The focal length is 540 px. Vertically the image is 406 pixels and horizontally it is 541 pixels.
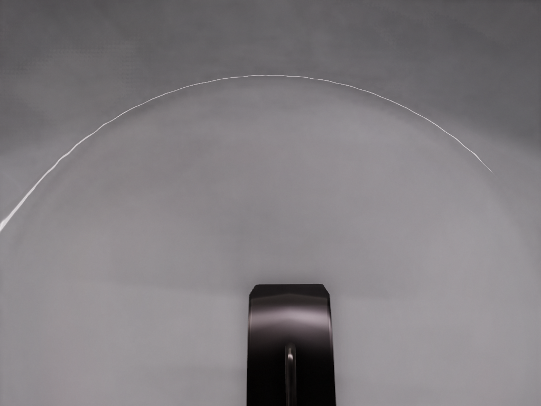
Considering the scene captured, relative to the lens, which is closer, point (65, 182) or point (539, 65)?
point (539, 65)

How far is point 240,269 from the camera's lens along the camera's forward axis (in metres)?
0.114

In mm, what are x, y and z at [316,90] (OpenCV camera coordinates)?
(9, -23, 110)

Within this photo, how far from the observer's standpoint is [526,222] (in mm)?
110

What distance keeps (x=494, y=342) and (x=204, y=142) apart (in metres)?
0.074

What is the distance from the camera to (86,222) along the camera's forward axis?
0.116 metres

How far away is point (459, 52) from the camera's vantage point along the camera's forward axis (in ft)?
0.325

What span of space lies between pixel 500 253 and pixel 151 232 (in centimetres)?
7.3

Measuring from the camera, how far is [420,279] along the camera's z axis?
0.113 metres

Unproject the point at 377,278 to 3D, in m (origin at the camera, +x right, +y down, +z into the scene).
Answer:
(0.023, 0.016, 0.113)

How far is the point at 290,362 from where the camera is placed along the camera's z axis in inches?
3.00

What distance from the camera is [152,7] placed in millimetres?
99

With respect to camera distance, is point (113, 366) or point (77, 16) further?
point (113, 366)

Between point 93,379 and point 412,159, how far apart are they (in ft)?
0.275

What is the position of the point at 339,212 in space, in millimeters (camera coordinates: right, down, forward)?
(15, 2, 113)

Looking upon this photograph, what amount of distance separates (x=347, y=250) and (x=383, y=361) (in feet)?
0.083

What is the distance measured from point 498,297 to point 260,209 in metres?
0.053

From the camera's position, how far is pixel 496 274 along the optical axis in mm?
113

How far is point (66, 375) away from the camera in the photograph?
4.71 inches

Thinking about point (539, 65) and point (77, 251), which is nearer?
point (539, 65)

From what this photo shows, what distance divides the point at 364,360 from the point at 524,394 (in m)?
0.035
